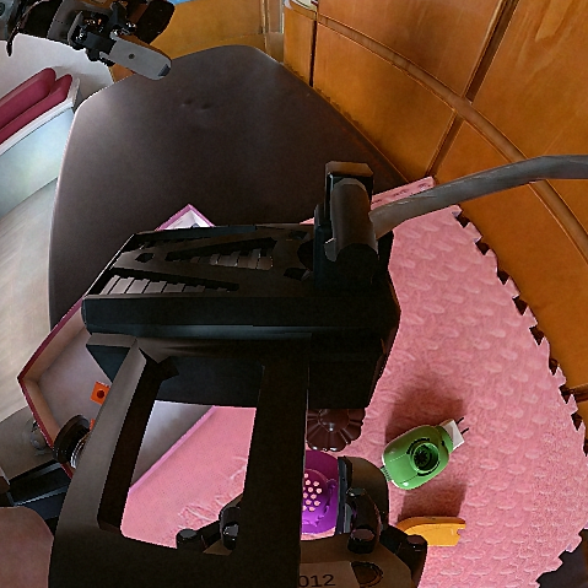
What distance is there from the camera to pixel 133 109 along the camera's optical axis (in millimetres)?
539

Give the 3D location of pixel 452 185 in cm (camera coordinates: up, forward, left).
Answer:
(1.3, 3.1, -1.8)

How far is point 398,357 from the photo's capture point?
0.296 metres

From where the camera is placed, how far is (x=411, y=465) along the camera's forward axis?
0.224 meters

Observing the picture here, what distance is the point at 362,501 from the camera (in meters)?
0.099

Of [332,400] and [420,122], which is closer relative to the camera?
[332,400]

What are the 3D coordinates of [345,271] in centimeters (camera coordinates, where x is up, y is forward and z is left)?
(0.2, 2.8, -0.5)

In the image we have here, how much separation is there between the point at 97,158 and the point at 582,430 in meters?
0.917

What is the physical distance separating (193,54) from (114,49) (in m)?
0.797

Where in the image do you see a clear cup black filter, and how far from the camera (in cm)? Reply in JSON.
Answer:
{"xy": [66, 433], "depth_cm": 20.9}

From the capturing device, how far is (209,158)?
1.430 ft

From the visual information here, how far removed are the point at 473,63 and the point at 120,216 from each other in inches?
20.03

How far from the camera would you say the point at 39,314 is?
89.8 cm

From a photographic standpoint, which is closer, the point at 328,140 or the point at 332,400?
the point at 332,400

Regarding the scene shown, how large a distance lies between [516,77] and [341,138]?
31.0cm

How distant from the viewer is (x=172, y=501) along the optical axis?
23.6 centimetres

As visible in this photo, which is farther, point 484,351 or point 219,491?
point 484,351

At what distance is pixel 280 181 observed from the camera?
1.360ft
